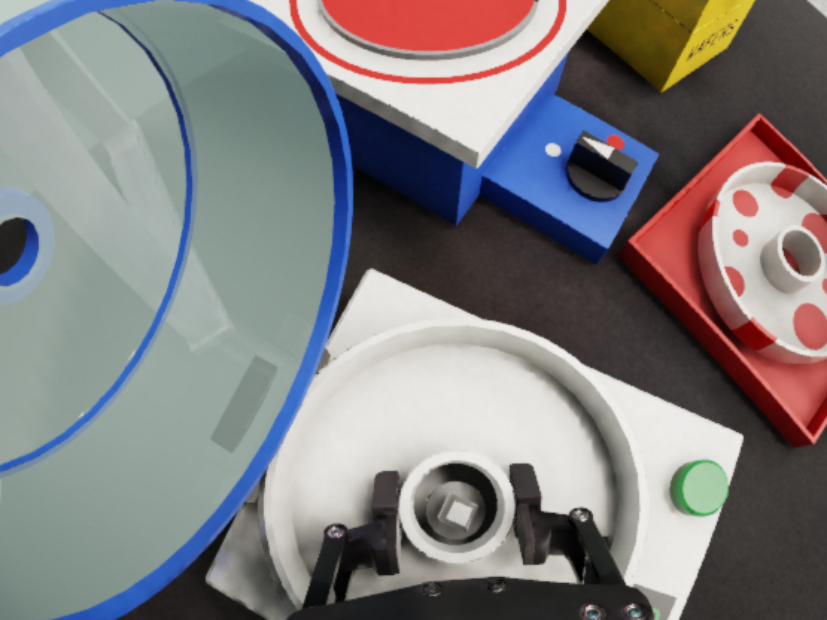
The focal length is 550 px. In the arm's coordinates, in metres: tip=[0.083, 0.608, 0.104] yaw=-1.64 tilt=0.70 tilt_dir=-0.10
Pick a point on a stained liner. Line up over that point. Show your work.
Stained liner: pixel (784, 216)
Spot straight below the gripper: (453, 494)
Error right in the picture ≈ 0.228 m
Error up in the picture ≈ 0.140 m
Picture right, in the arm's axes = (cos(yaw), sin(yaw)) = (cos(-1.64), sin(-1.64)) = (-0.069, -0.998)
Picture up, in the arm's axes = (-sin(yaw), cos(yaw)) = (0.998, -0.069)
Move = error right · picture right + error up · picture up = 0.228 · (-0.069, -0.998) + 0.140 · (0.998, -0.069) = (0.124, -0.237) m
Goal = tip + move = (0.083, 0.608) + (0.124, -0.237) = (0.207, 0.371) m
Length of the move = √(0.124² + (-0.237)²) = 0.267 m
Lined up already (within 0.02 m)? 0.267 ≥ 0.02, so no
